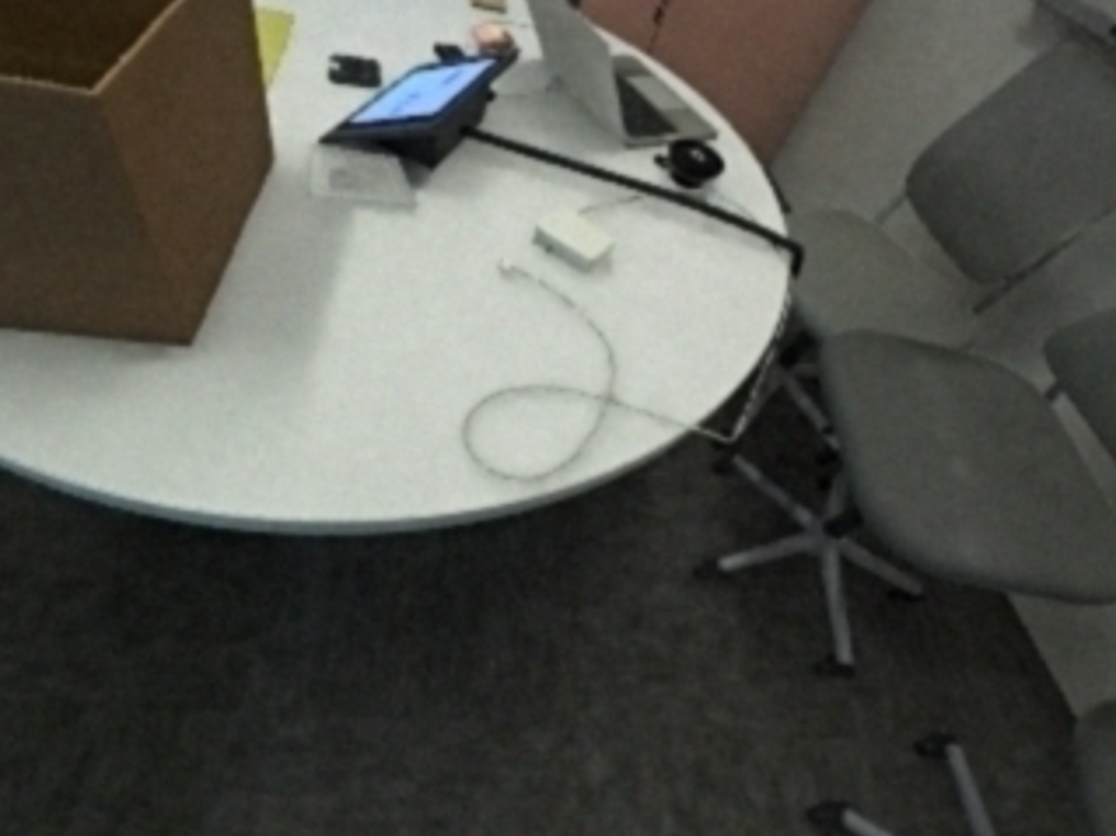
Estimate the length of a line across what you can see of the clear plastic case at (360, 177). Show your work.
Actual span ~ 13.4 cm
Endpoints: (308, 172), (408, 183)
Span in pixels = sqrt((408 - 308)**2 + (183 - 172)**2) = 101 px
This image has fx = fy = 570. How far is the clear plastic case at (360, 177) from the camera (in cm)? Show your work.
Distance = focal length * actual span / span in pixels = 570 * 13.4 / 101 = 75.6 cm
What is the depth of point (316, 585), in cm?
115.4
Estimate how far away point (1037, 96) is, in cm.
125.7
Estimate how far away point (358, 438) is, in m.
0.56
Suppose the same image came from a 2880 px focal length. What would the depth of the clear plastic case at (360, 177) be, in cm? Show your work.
Distance = focal length * actual span / span in pixels = 2880 * 13.4 / 101 = 382.1 cm
